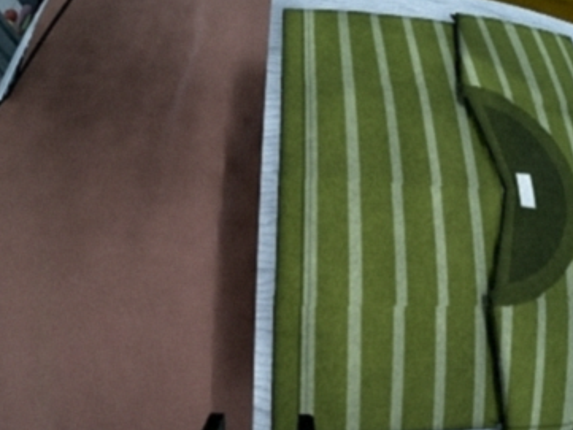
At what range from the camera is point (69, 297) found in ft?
1.087

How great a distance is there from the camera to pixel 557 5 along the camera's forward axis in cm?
39.7

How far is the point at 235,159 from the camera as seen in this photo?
0.367 m

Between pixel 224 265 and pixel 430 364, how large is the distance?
191 millimetres

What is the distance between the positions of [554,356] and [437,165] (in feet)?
0.464

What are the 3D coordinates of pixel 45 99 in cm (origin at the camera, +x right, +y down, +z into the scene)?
(-27.4, -14.2, 40.0)

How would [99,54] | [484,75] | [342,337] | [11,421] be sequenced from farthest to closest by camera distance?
[99,54]
[11,421]
[484,75]
[342,337]

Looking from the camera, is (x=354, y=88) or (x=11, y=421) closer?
(x=354, y=88)

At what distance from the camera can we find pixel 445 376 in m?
0.206

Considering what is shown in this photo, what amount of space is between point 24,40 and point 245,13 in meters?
0.305

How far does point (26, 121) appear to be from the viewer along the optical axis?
39.1 cm

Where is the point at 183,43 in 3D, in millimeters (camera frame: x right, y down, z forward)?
(-112, -191, 414)

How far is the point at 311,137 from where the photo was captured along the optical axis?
0.830ft

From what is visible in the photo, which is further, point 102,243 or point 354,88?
point 102,243

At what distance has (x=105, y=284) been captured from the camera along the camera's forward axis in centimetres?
33.5

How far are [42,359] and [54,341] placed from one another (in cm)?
2.3

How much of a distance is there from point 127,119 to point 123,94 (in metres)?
0.035

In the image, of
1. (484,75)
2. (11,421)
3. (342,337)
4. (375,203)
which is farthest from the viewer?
(11,421)

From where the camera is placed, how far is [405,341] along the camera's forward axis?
0.213 metres

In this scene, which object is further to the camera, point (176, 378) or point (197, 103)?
point (197, 103)

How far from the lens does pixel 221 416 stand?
0.141 meters

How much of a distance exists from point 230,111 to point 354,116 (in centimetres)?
16.4

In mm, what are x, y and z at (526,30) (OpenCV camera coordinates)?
(199, -163, 281)
